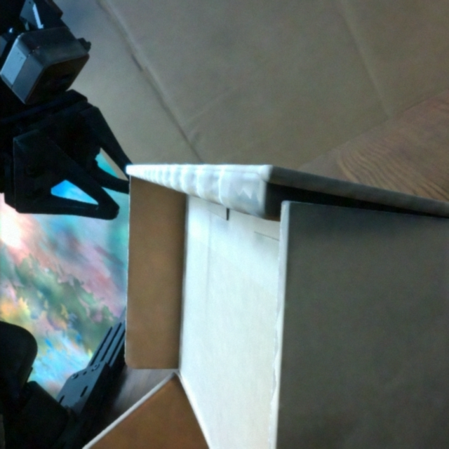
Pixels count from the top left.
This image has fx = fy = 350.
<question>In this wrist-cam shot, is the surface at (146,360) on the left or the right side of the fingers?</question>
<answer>Left.</answer>
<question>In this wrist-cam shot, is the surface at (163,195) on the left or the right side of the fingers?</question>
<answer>Left.</answer>
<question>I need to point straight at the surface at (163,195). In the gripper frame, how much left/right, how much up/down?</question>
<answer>Left 3.6 cm, up 3.7 cm.</answer>
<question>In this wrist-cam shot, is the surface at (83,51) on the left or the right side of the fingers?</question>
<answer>Left.</answer>
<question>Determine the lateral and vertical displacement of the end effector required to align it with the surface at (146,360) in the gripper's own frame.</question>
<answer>Left 5.1 cm, down 7.6 cm.</answer>
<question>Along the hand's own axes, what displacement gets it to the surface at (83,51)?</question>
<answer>Left 8.9 cm, up 13.0 cm, forward 17.6 cm.</answer>
